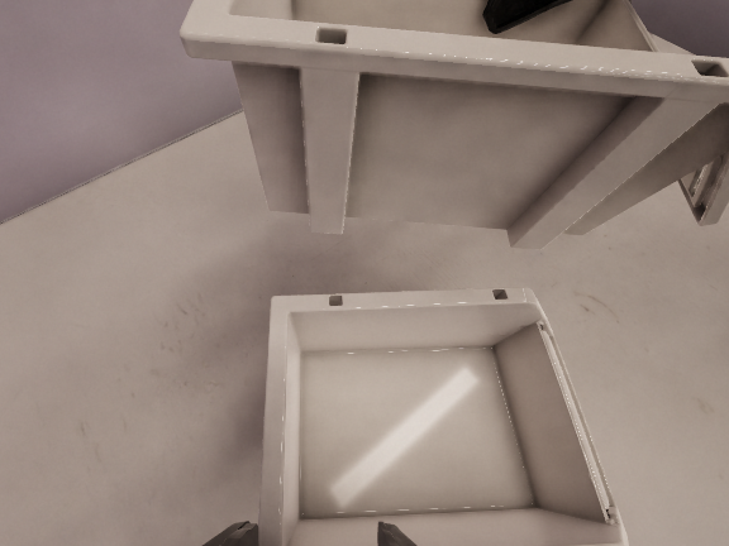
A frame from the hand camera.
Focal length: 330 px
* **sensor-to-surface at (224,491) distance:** 259 mm
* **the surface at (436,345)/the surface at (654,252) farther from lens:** the surface at (654,252)
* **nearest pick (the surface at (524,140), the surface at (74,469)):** the surface at (524,140)
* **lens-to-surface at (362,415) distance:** 219 mm
